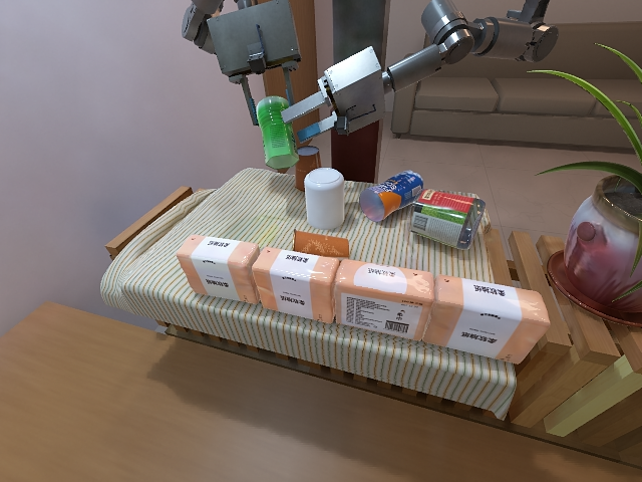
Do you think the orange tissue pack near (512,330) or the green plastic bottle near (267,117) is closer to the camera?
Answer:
the orange tissue pack
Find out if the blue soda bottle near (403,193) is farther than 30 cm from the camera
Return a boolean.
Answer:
true
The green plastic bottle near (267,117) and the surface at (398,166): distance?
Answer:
202.9 cm
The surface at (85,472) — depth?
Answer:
53.1 cm
